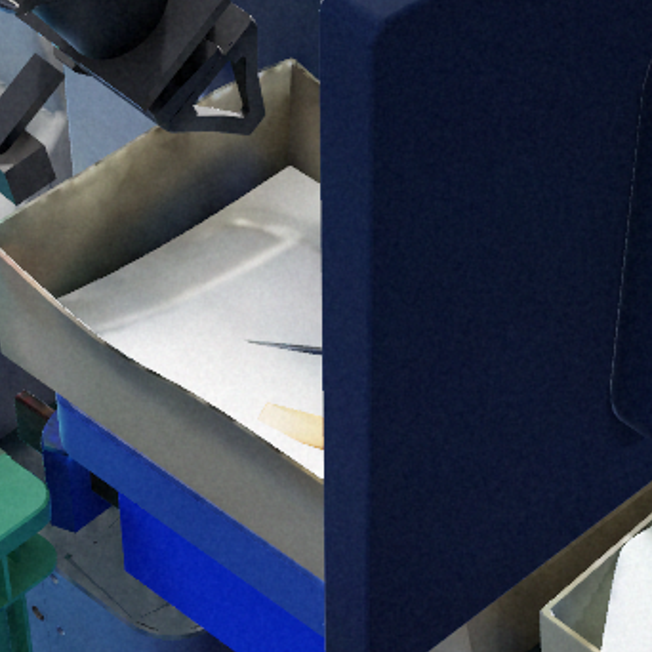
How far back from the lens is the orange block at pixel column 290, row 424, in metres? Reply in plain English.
1.25 m from the camera.
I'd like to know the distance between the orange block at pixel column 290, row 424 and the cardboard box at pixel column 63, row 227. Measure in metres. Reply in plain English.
0.17 m
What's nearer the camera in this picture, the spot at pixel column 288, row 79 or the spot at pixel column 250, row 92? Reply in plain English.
The spot at pixel column 250, row 92 is nearer.
